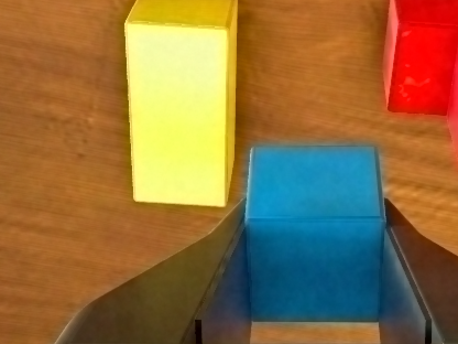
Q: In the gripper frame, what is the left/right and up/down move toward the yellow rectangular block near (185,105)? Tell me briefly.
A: Jog 39 mm left and 17 mm up.
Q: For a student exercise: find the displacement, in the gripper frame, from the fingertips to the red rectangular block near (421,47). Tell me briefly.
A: Go 28 mm right, 35 mm up and 53 mm forward.
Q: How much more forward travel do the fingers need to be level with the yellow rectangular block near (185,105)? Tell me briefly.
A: It's 61 mm.
